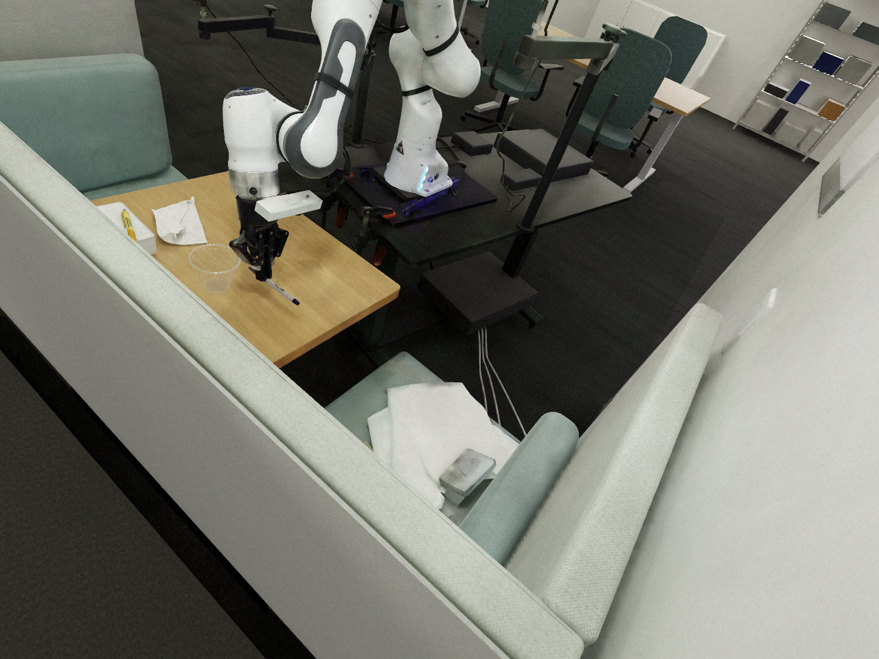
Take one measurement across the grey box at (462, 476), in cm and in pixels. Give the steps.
Real span ≈ 13.7 cm
Opposite edges: (444, 495), (484, 455)
Span in pixels = √((484 − 444)² + (495 − 455)²) = 57 px
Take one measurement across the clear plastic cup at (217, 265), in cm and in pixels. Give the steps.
Real span ≈ 10.2 cm
Opposite edges: (205, 244), (230, 287)
Span in pixels = √((230 − 205)² + (287 − 244)²) = 50 px
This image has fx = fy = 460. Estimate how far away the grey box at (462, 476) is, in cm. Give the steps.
Distance from the camera = focal length × real span / span in pixels = 460 × 13.7 / 57 = 110.6 cm
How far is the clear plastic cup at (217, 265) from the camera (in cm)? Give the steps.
Distance from the camera = focal length × real span / span in pixels = 460 × 10.2 / 50 = 93.8 cm
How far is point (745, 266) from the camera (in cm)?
125.8
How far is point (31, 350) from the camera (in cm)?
160.7
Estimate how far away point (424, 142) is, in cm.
127.0
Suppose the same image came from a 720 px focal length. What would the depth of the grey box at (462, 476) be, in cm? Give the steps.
Distance from the camera = focal length × real span / span in pixels = 720 × 13.7 / 57 = 173.1 cm
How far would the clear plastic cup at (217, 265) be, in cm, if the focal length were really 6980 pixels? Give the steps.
Distance from the camera = focal length × real span / span in pixels = 6980 × 10.2 / 50 = 1423.9 cm
